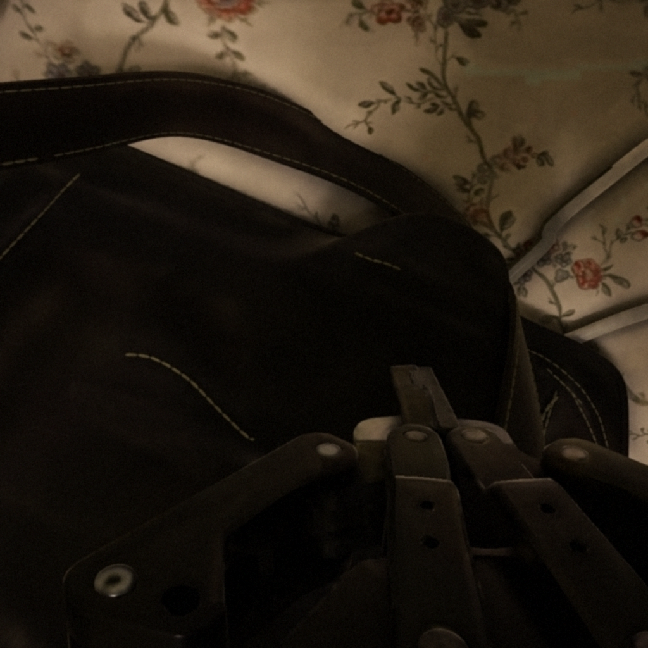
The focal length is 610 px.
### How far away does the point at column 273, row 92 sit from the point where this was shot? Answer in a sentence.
The point at column 273, row 92 sits about 29.0 centimetres away.

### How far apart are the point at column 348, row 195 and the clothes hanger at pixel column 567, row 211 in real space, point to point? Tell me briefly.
Roughly 10.3 centimetres.

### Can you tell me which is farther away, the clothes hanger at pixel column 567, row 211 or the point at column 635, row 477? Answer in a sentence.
It's the clothes hanger at pixel column 567, row 211.

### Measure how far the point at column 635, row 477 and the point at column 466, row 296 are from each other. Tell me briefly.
Approximately 11.8 centimetres.

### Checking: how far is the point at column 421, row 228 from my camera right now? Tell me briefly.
Looks like 23.9 centimetres.

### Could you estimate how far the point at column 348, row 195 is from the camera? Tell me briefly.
Somewhere near 29.9 centimetres.

